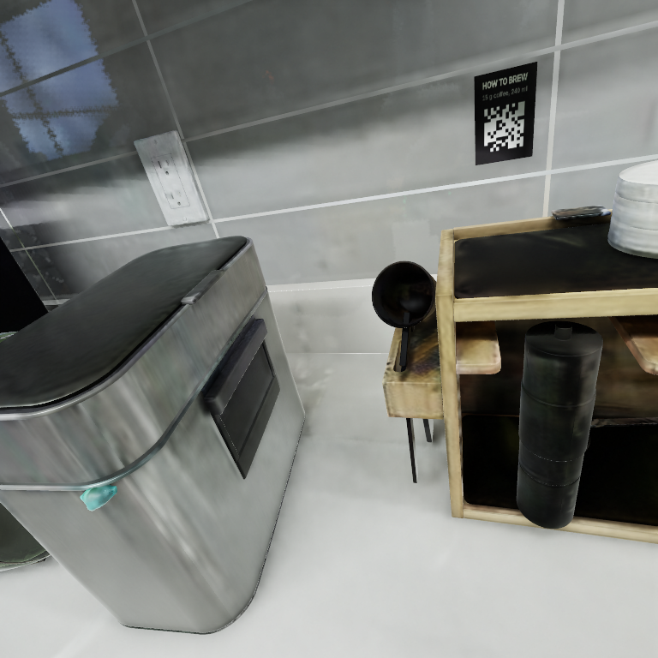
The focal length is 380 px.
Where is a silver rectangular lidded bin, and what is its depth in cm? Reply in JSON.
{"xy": [181, 479], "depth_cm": 21.4}
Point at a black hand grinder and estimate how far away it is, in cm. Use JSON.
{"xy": [559, 388], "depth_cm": 20.9}
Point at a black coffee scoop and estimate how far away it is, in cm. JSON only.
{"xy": [409, 294], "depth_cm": 28.1}
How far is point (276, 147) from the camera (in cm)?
43.7
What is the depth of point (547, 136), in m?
0.36
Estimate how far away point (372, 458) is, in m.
0.37
